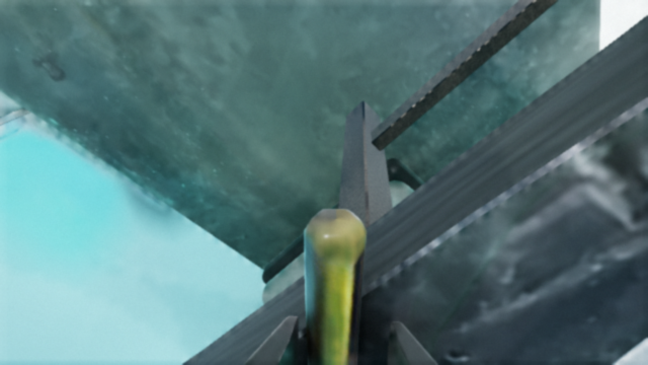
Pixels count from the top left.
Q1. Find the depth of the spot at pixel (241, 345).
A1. Roughly 0.141 metres.

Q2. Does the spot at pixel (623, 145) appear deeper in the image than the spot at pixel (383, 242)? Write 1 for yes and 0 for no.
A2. 0

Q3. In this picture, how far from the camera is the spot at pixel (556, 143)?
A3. Roughly 0.085 metres.

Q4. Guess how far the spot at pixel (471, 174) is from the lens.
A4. Roughly 0.102 metres.

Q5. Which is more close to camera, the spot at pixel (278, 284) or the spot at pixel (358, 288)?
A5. The spot at pixel (358, 288).

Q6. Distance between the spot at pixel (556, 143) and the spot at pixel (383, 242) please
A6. Roughly 0.053 metres.

